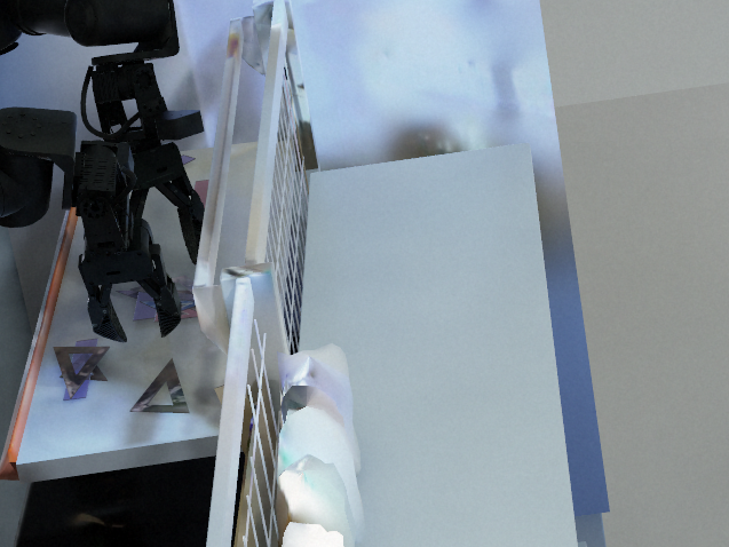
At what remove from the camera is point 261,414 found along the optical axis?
3.096 metres

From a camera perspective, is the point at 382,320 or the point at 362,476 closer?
the point at 362,476

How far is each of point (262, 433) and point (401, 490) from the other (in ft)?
0.542

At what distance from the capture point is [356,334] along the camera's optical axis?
3434 mm

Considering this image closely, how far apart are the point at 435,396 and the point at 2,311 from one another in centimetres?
122.5

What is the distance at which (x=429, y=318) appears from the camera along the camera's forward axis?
11.296ft

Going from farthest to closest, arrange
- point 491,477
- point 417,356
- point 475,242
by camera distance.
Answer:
point 475,242, point 417,356, point 491,477

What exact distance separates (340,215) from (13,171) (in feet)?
2.468

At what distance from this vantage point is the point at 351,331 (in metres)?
3.445

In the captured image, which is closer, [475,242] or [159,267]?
[159,267]

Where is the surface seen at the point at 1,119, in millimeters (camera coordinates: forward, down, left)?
(3116, -171, 404)

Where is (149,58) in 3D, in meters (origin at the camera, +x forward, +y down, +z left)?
(3.585, -0.275, 0.276)

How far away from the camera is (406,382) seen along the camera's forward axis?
3297 mm

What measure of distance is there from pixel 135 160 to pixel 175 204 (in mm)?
104

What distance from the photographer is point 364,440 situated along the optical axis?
318.6cm

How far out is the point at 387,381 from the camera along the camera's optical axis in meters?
3.308

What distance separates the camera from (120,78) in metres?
3.538
